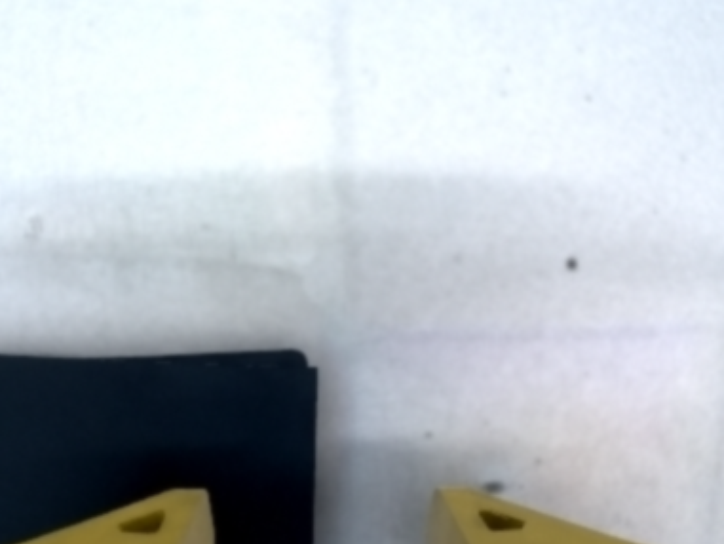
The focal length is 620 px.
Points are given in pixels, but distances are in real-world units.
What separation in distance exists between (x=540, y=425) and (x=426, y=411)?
24mm

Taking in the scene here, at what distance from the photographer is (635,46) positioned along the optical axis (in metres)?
0.119

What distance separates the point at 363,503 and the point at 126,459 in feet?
0.152

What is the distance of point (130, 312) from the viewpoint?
0.364ft

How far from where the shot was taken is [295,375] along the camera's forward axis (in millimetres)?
108

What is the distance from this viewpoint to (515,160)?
0.116 m

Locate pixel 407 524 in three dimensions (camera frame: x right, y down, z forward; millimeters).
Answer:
(10, 49, 115)

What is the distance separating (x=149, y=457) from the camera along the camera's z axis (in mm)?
106

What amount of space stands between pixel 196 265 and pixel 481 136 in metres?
0.059

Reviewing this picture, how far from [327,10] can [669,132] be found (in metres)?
0.075

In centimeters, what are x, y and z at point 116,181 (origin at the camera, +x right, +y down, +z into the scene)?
(-4.6, -1.8, 11.1)

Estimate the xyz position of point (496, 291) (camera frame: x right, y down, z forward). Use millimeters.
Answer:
(26, 4, 116)

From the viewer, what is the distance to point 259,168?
11.3 centimetres

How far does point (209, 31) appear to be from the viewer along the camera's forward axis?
0.112 m

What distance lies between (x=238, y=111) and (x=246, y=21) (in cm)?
1.8

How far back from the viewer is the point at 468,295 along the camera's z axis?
116 millimetres

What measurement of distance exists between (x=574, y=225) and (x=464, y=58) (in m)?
0.039

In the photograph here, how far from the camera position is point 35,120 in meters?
0.109
